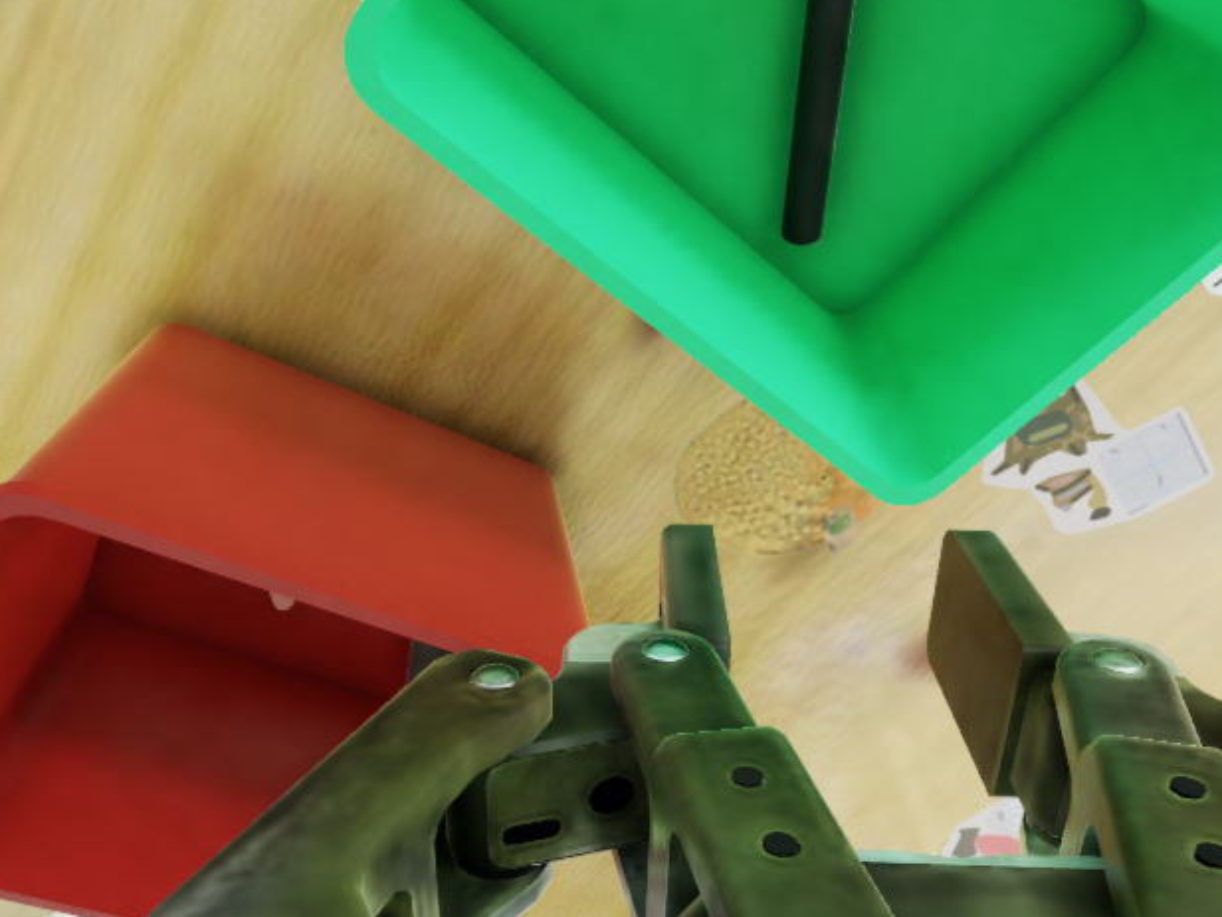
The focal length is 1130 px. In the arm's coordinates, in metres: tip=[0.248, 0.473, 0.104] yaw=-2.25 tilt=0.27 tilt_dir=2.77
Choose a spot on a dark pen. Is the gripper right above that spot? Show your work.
Dark pen: pixel (813, 111)
Where the gripper would land: (730, 286)
Gap right in the image ≈ 0.019 m
Gap up in the image ≈ 0.028 m
Image right, in the arm's axes = (cos(yaw), sin(yaw)) = (cos(-2.25), sin(-2.25)) = (-0.628, -0.778)
Image up, in the arm's axes = (-sin(yaw), cos(yaw)) = (0.778, -0.628)
Move = gap right × image right + gap up × image up = 0.019 × (-0.628, -0.778) + 0.028 × (0.778, -0.628) = (0.010, -0.032) m
New position = tip + move = (0.248, 0.473) + (0.010, -0.032) = (0.258, 0.441) m
Length of the move = √(0.010² + (-0.032)²) = 0.034 m
Lined up (within 0.02 m)? 0.034 ≥ 0.02, so no
